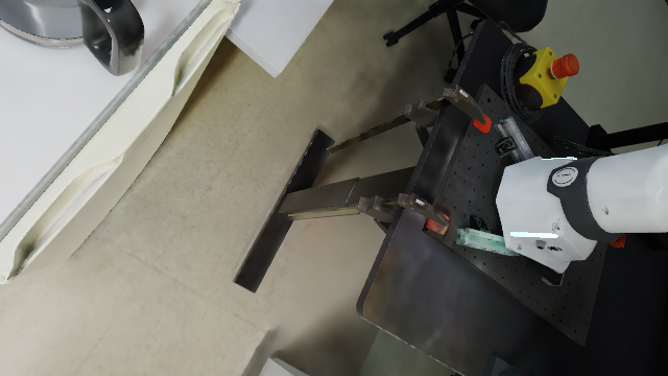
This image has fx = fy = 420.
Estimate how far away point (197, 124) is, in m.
1.383
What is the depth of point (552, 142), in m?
0.857
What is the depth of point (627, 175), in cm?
53.8
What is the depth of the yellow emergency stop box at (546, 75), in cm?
79.5
